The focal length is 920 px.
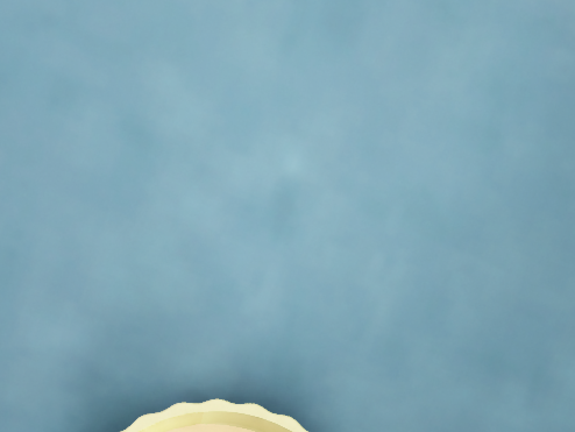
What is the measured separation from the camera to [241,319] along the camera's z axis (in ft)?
0.528

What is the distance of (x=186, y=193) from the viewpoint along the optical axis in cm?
15.8

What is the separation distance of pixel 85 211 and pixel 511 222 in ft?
0.245

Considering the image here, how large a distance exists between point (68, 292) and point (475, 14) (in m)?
0.085

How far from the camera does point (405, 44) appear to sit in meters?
0.160

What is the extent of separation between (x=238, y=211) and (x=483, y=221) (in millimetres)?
43

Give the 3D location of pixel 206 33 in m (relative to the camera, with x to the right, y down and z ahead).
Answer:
(-0.014, -0.031, 0.157)

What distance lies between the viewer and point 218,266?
0.160m

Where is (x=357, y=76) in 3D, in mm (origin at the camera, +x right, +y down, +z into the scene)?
(12, -24, 160)

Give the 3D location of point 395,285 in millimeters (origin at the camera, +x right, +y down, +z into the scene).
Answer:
(19, 12, 163)

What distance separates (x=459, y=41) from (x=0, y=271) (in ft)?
0.291

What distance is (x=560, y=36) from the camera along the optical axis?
0.163 metres

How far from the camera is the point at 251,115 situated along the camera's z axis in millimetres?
159

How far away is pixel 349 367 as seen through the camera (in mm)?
163

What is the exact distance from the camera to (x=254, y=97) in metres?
0.158

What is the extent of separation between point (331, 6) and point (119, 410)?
79mm

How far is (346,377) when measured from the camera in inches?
6.44
